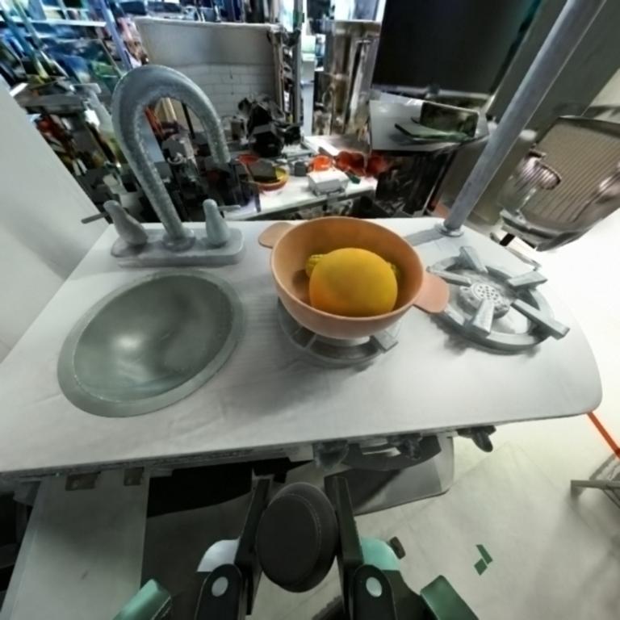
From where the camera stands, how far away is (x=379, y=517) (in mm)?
802

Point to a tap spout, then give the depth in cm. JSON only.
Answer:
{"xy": [153, 81], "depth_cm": 18.0}

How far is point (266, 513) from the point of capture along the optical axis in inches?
2.37

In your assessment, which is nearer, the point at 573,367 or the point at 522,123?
the point at 573,367

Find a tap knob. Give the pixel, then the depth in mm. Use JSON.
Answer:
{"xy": [131, 236], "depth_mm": 256}

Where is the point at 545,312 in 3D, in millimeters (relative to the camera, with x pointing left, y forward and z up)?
(-253, 236, -3)

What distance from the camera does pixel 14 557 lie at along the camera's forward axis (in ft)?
1.263

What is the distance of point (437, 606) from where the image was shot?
0.061 m

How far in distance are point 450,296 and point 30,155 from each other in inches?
18.78

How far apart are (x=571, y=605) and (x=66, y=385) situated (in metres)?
1.458

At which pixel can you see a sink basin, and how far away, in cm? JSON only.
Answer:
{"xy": [185, 311], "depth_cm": 28.3}

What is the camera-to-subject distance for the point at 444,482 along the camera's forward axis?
1.160ft

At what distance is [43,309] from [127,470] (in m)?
0.251

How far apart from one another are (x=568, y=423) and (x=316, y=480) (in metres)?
1.203

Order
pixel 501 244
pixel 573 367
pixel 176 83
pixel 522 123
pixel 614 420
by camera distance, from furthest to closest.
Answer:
pixel 501 244
pixel 614 420
pixel 522 123
pixel 573 367
pixel 176 83

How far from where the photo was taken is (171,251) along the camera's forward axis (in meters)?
0.268

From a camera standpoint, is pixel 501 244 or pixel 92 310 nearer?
pixel 92 310

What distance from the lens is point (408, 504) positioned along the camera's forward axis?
826 mm

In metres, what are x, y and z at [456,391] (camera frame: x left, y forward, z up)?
(-0.129, 0.194, -0.071)

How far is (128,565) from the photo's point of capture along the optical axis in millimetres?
287
